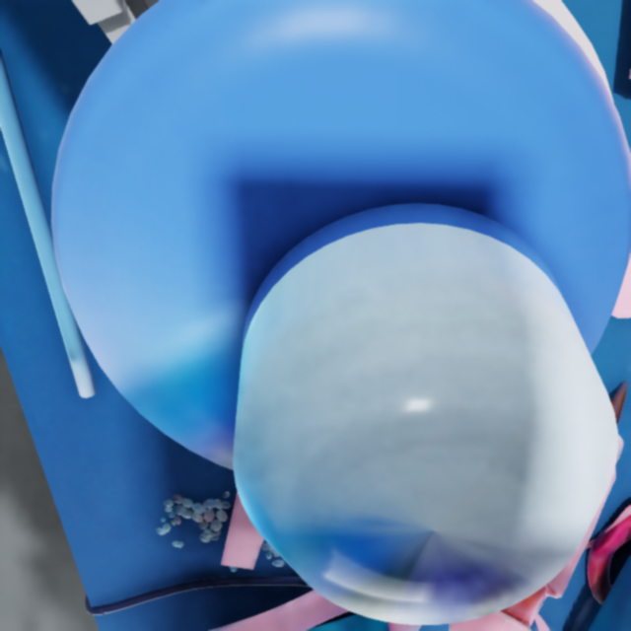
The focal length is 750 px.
measured depth of the surface at (547,576): 6.1 cm
measured depth of the scissors near (600,582): 36.8 cm
measured depth of the glue gun cable near (203,585): 38.2 cm
measured depth of the surface at (151,277): 7.5 cm
measured depth of the surface at (459,101): 6.6 cm
measured depth of the surface at (111,358): 8.0 cm
